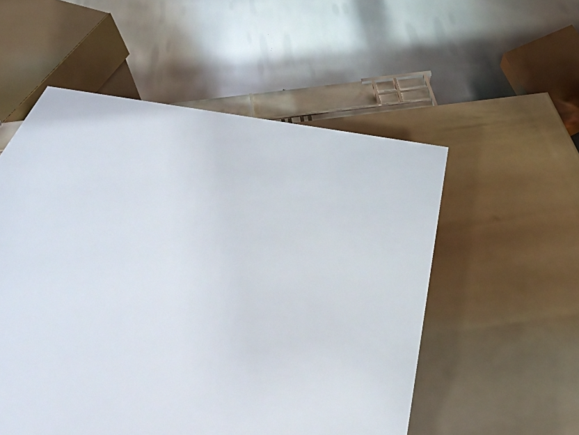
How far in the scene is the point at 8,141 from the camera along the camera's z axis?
0.576 m

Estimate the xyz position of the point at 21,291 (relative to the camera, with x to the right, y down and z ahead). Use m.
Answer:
(-0.146, 0.040, 0.360)

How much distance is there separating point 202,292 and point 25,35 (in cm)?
99.0

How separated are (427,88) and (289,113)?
0.429 feet

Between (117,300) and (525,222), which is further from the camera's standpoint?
(525,222)

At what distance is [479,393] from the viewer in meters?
0.409

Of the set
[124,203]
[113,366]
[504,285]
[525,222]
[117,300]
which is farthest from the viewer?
[525,222]

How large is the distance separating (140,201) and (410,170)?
16.6 centimetres

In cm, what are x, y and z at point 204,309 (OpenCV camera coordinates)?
(-4.5, 4.9, 34.6)

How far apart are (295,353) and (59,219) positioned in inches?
6.52

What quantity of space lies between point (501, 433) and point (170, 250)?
0.764ft

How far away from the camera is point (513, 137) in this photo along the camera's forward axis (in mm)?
535

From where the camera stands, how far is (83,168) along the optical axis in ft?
1.344

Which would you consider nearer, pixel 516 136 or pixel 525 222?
pixel 525 222

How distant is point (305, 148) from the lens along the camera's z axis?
0.409 metres

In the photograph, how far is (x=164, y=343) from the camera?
0.336 metres

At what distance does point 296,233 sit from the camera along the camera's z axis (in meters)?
0.371

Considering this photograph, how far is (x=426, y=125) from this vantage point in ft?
1.801

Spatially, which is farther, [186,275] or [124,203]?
[124,203]

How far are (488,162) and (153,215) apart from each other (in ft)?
0.932

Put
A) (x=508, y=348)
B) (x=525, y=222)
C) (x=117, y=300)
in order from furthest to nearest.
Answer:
(x=525, y=222), (x=508, y=348), (x=117, y=300)

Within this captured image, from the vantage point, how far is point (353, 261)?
0.357 m

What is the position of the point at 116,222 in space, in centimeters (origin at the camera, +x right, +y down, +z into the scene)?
(-10.2, 0.3, 38.3)
